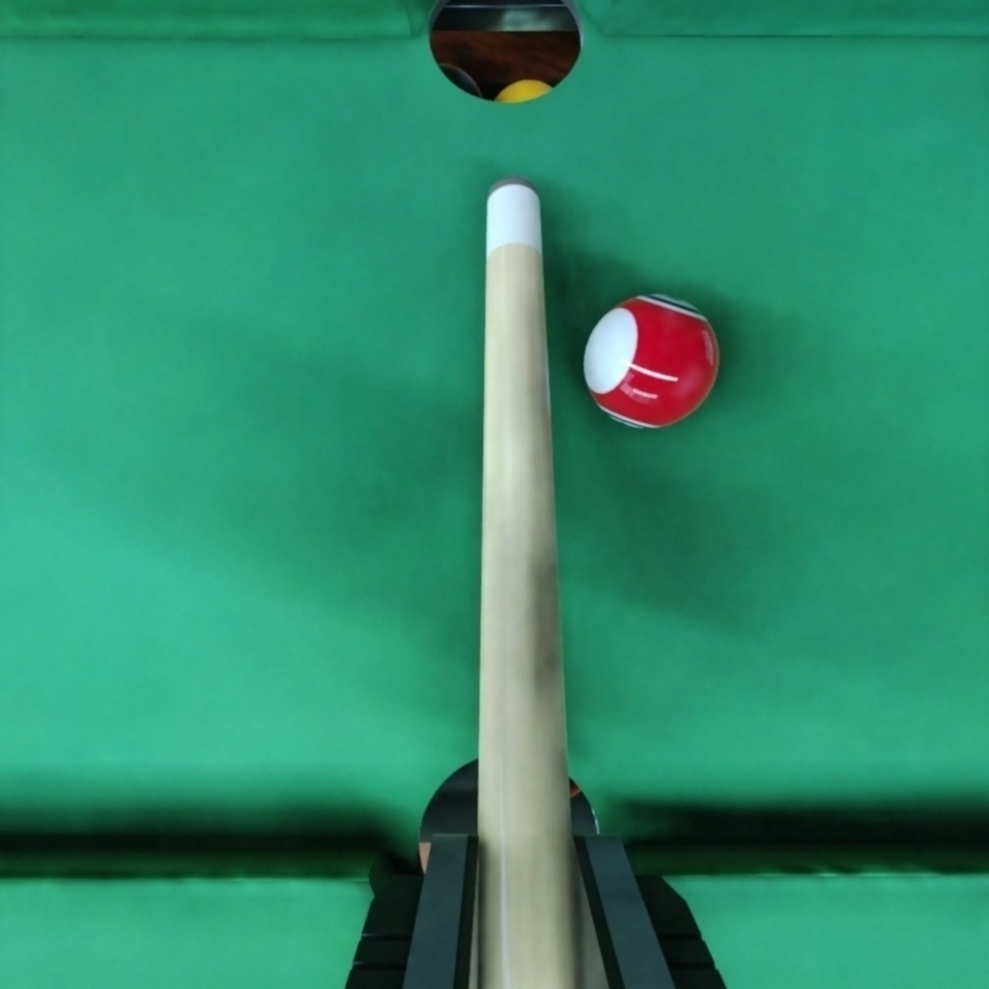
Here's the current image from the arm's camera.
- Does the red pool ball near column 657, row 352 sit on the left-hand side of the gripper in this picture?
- nope
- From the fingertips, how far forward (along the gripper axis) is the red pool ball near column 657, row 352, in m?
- 0.024 m
